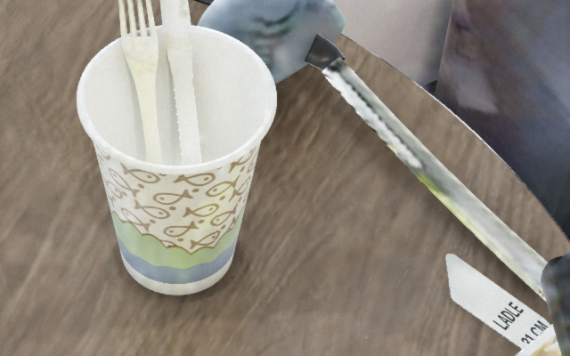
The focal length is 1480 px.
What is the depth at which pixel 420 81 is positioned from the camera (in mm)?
1745

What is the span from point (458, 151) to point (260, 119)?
0.157 meters

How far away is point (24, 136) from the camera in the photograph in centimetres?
77.9

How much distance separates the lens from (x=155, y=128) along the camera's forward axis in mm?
684

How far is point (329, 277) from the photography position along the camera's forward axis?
28.84 inches

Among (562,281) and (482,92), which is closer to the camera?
(562,281)

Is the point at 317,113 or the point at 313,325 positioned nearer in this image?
the point at 313,325

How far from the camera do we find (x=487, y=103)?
1.549 meters

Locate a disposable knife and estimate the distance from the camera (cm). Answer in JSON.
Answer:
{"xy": [181, 38], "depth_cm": 67.8}

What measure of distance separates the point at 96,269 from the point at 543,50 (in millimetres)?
860

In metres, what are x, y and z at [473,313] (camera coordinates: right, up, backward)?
(0.092, -0.066, -0.720)

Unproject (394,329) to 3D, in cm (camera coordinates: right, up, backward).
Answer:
(5.3, -7.4, -71.5)

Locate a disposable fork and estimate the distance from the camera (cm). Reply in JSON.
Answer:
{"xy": [145, 71], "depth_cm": 67.1}

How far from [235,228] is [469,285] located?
0.405ft

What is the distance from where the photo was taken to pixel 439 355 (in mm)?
707

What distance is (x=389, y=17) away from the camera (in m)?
1.625

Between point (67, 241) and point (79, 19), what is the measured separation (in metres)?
0.158

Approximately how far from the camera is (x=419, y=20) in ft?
5.430

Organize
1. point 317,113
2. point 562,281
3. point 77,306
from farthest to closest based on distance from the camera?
point 317,113 → point 77,306 → point 562,281
